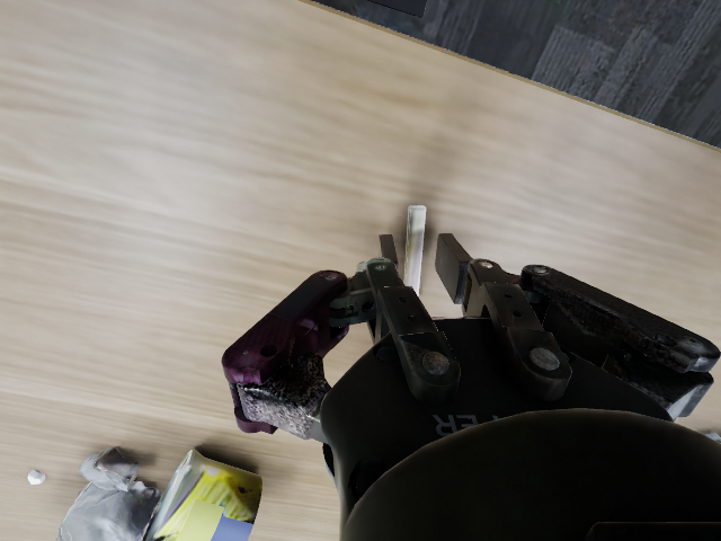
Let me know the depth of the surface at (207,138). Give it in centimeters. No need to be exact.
Looks like 15 cm.
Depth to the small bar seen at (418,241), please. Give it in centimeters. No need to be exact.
Its depth is about 18 cm.
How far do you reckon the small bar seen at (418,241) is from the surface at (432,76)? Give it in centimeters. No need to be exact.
About 8 cm, straight-line.
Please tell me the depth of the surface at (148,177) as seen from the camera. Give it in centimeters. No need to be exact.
Roughly 16 cm from the viewpoint.
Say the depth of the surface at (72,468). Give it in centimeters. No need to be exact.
About 28 cm.
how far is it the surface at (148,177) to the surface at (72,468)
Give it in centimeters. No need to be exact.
It comes to 29 cm.
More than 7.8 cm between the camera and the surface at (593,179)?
yes
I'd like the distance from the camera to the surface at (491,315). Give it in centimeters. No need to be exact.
10 cm.
